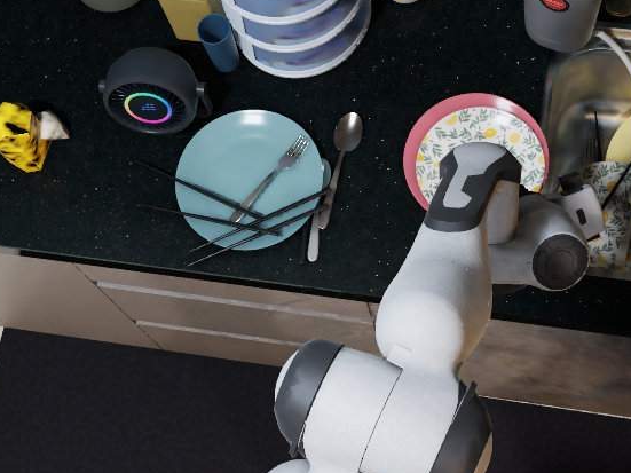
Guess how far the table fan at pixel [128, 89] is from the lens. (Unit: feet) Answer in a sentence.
As far as I can tell, the table fan at pixel [128, 89] is 6.4 ft from the camera.

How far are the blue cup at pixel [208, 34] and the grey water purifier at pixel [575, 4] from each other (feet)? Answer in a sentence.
As the crow flies, the blue cup at pixel [208, 34] to the grey water purifier at pixel [575, 4] is 1.9 ft.

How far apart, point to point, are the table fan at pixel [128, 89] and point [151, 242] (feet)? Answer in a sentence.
In the real scene, the table fan at pixel [128, 89] and point [151, 242] are separated by 0.8 ft, point to point.

